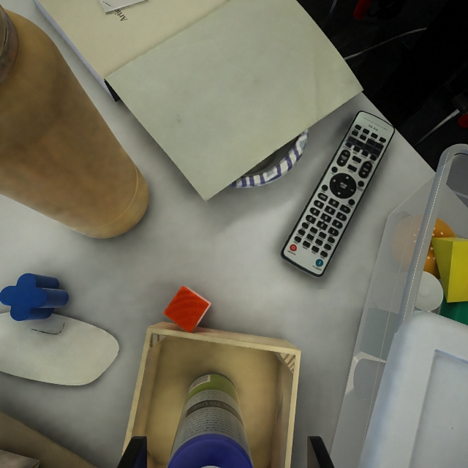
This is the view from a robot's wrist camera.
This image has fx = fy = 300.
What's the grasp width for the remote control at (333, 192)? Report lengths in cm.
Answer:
5.0cm.
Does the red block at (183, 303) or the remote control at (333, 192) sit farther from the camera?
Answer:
The remote control.
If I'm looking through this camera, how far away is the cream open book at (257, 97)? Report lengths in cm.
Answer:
32.7cm.
